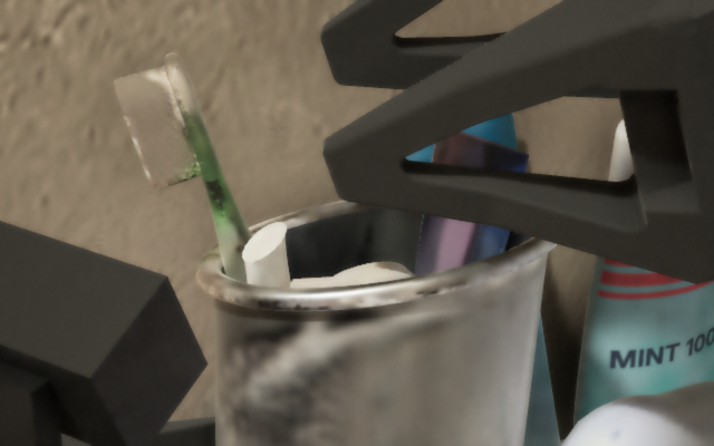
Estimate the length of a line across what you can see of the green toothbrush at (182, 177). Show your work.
Physical size ≈ 1.5 cm
Endpoints: (152, 189), (219, 163)
Apparent size = √((219 − 152)² + (189 − 163)²) = 72 px
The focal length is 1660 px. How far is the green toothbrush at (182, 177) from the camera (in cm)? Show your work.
Distance = focal length × physical size / apparent size = 1660 × 1.5 / 72 = 34.6 cm
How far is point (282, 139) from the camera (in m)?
0.410
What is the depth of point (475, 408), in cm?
36.7
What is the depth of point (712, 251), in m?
0.322
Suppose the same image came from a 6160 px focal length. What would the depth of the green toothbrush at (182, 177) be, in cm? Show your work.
Distance = focal length × physical size / apparent size = 6160 × 1.5 / 72 = 128.3 cm
